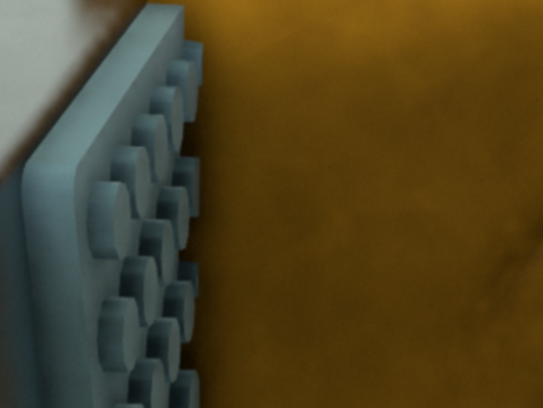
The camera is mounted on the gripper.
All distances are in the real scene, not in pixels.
Can you measure the point at [538, 246] to the point at [369, 203]?
Answer: About 0.9 centimeters
I'd like the distance from the camera to the point at [494, 236].
Answer: About 7.6 centimeters
Any idea how far the point at [235, 366] is from the point at [413, 302]?
Answer: About 1.0 centimeters
